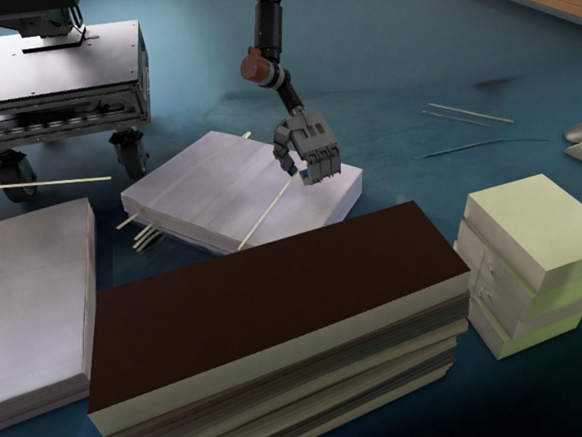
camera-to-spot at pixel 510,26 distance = 92.0in
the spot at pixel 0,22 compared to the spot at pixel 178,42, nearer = the spot at pixel 0,22
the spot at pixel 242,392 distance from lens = 24.8in
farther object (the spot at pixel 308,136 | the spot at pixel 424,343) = the spot at pixel 308,136
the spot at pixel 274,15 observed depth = 45.6in
